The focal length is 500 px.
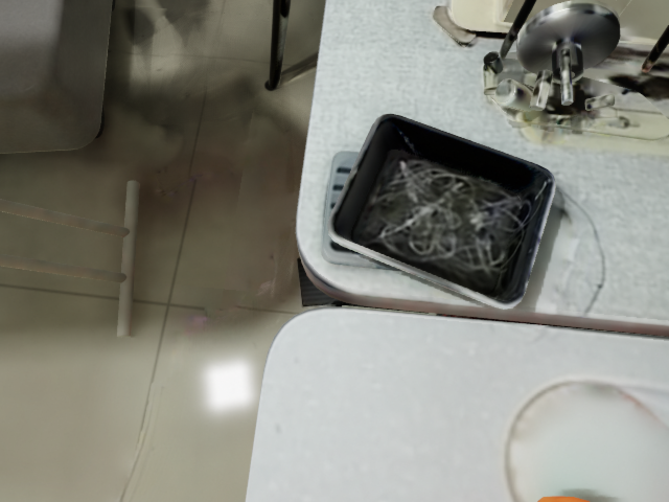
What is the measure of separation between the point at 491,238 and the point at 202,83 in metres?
1.05

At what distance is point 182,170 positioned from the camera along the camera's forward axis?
113.4cm

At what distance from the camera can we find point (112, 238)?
109.0 centimetres

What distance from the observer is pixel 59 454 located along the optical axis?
96.5 centimetres

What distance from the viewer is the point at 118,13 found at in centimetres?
126.3

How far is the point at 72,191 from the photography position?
112.3 centimetres

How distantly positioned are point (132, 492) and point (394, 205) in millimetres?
891

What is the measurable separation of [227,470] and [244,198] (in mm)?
557

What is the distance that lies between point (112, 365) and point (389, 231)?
88.0 centimetres

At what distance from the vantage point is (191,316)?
3.407ft

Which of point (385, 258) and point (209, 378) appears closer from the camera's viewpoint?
point (385, 258)

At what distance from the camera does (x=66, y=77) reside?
958 mm

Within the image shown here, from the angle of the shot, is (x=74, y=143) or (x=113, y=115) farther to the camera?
(x=113, y=115)

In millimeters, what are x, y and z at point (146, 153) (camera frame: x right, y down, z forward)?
(-430, -224, 1149)

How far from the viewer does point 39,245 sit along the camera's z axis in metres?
1.09

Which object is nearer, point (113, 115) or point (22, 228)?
point (22, 228)

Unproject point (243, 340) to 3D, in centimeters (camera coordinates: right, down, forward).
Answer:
(-18.7, 18.2, 102.3)
